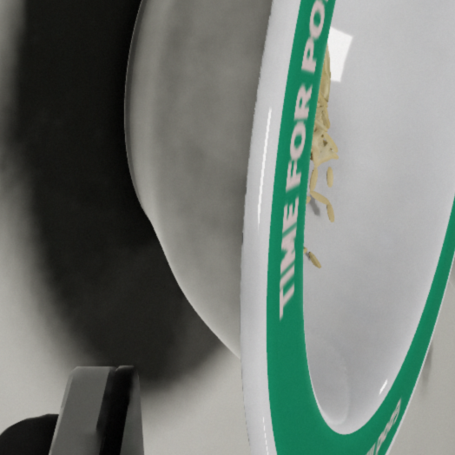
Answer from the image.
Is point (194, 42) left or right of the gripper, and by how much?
It comes to 1.5 centimeters to the left.
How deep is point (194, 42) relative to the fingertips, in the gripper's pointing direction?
I'd say 6.7 centimeters.
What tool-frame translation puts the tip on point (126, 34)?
That's 2.9 centimeters to the left, 1.4 centimeters up and 9.1 centimeters forward.
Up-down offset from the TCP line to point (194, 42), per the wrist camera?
You need 2.1 centimeters up.
